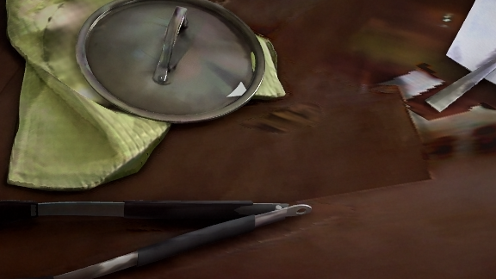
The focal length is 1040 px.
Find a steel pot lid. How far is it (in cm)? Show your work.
Location: (194, 47)
Opposite edges: (75, 57), (264, 57)
Size in pixels = 264 - 75 = 189 px
Real size ≈ 19.4 cm
Distance = focal length * real size / size in pixels = 1040 * 19.4 / 189 = 106.8 cm
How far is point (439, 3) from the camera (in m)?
1.177
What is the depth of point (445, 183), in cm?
98.4
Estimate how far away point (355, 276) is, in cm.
90.0
